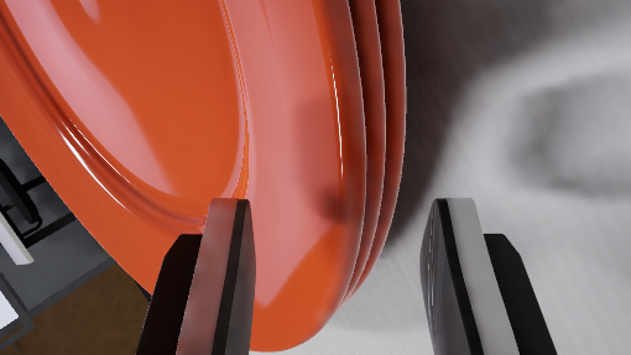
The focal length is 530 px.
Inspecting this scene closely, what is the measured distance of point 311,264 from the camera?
0.395 feet

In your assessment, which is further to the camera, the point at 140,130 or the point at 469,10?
the point at 140,130

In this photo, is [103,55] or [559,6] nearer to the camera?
[559,6]

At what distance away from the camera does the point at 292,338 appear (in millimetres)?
148

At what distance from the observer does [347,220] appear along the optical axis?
99 millimetres

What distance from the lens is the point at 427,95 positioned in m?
0.116

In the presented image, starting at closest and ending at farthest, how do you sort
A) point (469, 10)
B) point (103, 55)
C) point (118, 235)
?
1. point (469, 10)
2. point (103, 55)
3. point (118, 235)

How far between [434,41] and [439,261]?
4.5 centimetres

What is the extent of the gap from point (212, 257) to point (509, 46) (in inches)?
2.52

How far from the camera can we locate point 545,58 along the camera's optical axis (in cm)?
9.3

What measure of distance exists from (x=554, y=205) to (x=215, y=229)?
0.220 ft

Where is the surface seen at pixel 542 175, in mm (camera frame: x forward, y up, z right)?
(105, 0, 45)

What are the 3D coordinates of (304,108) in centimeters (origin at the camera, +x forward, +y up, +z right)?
(9.3, 1.2, -0.2)

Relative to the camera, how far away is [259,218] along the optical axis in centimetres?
13.8

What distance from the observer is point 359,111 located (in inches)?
3.40

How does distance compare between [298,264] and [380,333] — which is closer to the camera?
[298,264]

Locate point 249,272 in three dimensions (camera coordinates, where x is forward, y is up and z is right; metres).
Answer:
(0.097, -0.017, -0.012)

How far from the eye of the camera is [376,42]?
0.085 m

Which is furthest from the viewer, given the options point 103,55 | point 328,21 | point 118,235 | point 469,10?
point 118,235

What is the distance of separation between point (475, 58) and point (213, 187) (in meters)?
0.100

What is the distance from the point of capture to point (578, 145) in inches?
3.82

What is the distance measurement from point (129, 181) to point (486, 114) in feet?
0.553
